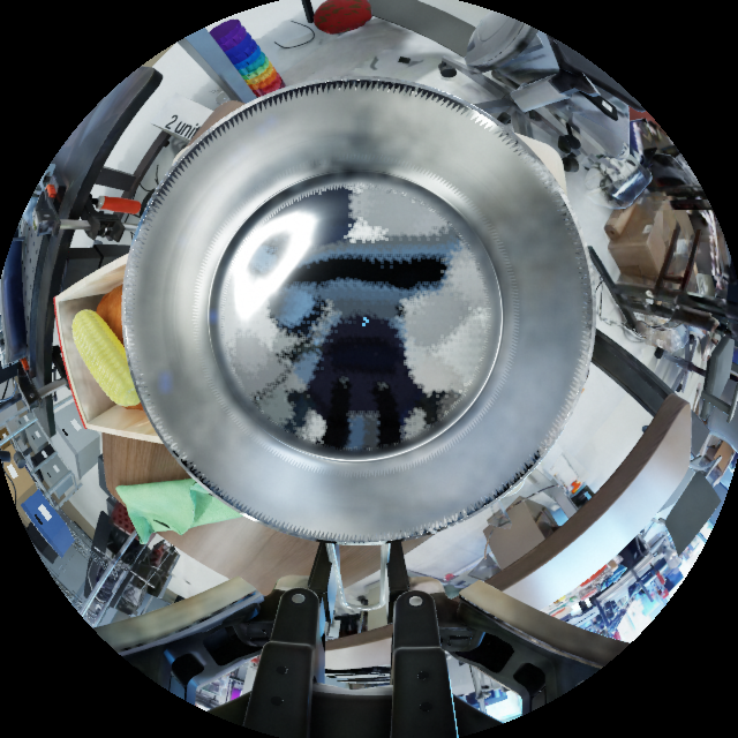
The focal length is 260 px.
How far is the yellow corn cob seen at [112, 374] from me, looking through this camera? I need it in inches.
4.2 in, roughly.

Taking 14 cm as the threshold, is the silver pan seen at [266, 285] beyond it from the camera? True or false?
False.

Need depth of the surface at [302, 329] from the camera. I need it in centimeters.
The depth is 7.6 cm.

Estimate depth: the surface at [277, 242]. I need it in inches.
Approximately 2.7 in.

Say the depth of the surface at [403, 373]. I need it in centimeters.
8.0 cm or so.

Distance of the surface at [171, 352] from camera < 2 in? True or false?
False.

